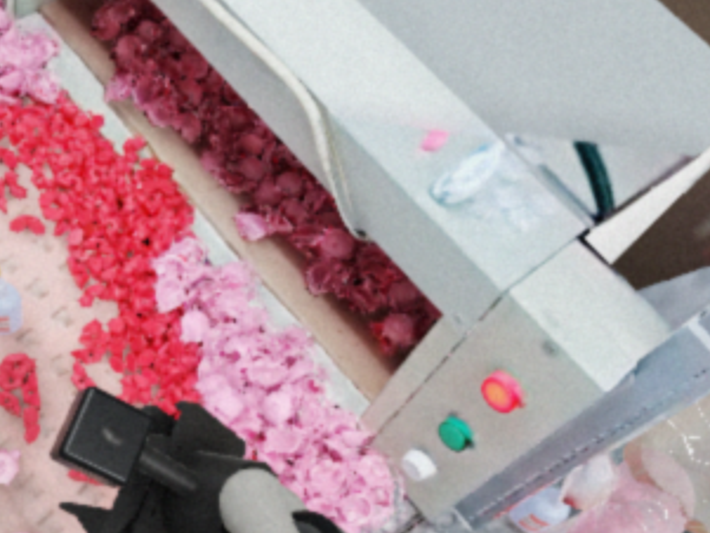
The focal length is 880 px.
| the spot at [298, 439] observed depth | 28 in. |
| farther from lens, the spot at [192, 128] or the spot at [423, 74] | The spot at [192, 128]. |
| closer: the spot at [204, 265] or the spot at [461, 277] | The spot at [461, 277]. |
